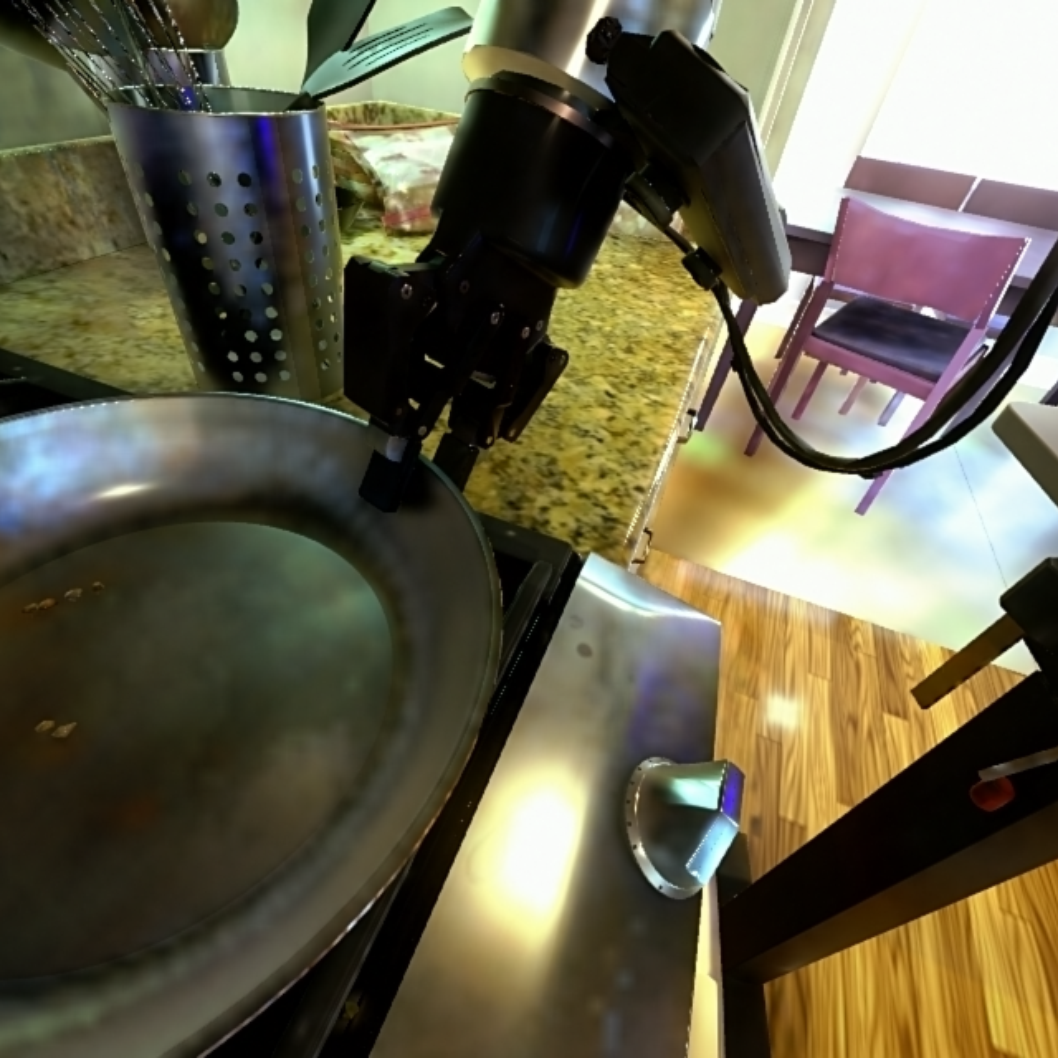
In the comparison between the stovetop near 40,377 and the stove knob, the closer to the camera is the stove knob.
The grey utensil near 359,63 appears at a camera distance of 32 cm.
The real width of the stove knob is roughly 4 cm.
